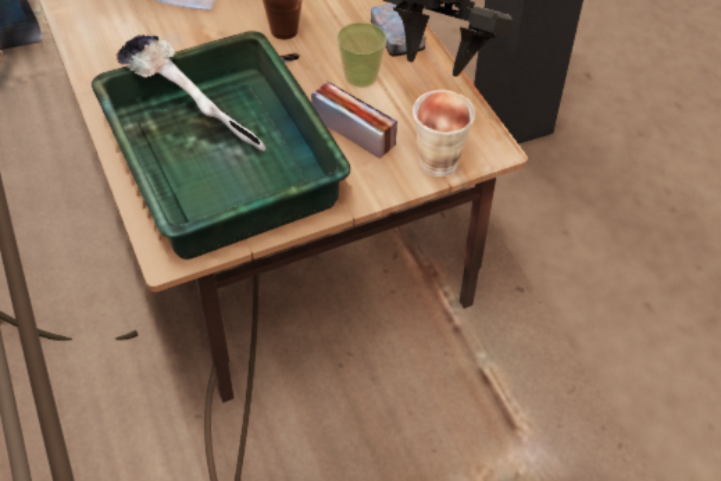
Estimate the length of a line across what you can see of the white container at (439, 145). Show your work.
True size ≈ 7.3 cm
Edges: (417, 133), (467, 133)
Apparent size = 467 − 417 = 50 px
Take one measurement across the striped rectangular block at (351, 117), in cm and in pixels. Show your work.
True size ≈ 14.9 cm
Edges: (311, 93), (395, 144)
Apparent size = √((395 − 311)² + (144 − 93)²) = 98 px
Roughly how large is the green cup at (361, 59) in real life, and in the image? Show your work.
True size ≈ 10.4 cm
Edges: (361, 22), (361, 87)
Apparent size = 87 − 22 = 65 px
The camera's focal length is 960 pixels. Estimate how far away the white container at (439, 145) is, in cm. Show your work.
Depth = focal length × true size / apparent size = 960 × 7.3 / 50 = 140.2 cm
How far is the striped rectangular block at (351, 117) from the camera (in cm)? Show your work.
Depth = focal length × true size / apparent size = 960 × 14.9 / 98 = 146.0 cm
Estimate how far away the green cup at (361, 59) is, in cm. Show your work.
Depth = focal length × true size / apparent size = 960 × 10.4 / 65 = 153.6 cm
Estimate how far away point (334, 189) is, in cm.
134.7
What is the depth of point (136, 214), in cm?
134.0
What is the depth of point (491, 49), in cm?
200.6
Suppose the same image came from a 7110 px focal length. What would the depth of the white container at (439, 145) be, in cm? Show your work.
Depth = focal length × true size / apparent size = 7110 × 7.3 / 50 = 1038.1 cm
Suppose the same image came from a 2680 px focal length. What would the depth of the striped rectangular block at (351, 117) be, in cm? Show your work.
Depth = focal length × true size / apparent size = 2680 × 14.9 / 98 = 407.5 cm
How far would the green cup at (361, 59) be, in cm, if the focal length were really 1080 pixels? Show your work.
Depth = focal length × true size / apparent size = 1080 × 10.4 / 65 = 172.8 cm
